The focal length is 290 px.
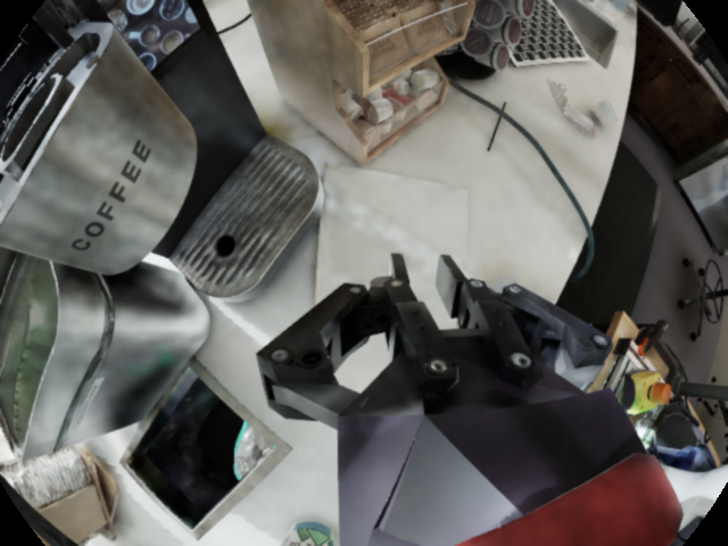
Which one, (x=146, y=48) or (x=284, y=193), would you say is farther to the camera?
(x=284, y=193)

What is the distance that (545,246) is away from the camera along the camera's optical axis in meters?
0.341

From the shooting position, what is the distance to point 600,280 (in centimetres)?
120.4

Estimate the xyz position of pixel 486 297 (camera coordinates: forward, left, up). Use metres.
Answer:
(0.116, -0.052, -0.010)

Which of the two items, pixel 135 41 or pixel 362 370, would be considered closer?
pixel 135 41

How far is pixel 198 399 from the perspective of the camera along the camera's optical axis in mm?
481

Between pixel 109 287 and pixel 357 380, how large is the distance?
0.881 feet

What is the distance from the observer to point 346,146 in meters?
0.343

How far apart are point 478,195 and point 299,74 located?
268 millimetres

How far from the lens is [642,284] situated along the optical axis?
3.941 feet

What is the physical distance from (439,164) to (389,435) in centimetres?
36.9

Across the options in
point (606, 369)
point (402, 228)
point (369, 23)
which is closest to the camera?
point (369, 23)

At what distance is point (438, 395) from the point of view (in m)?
0.072

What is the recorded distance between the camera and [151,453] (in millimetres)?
394

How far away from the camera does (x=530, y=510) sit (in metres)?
0.024

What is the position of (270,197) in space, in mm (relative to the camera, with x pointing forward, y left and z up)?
(311, 107, 86)

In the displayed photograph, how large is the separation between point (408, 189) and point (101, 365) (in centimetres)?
37.8

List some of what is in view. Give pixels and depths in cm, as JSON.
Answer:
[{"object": "wooden condiment organizer", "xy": [313, 35], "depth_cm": 19.1}, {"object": "drip plate", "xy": [262, 191], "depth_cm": 31.2}]
